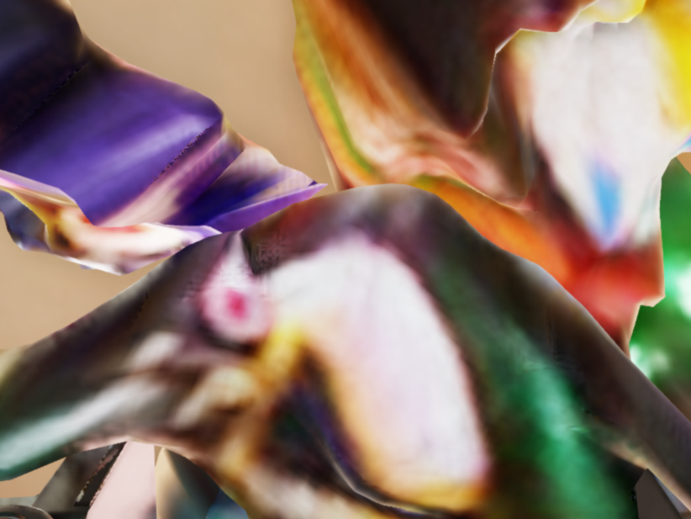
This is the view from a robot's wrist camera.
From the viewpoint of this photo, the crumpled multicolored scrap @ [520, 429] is 114 millimetres away.
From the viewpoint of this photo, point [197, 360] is 123 millimetres away.
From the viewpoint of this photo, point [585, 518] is 117 millimetres away.
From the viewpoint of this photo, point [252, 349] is 124 millimetres away.
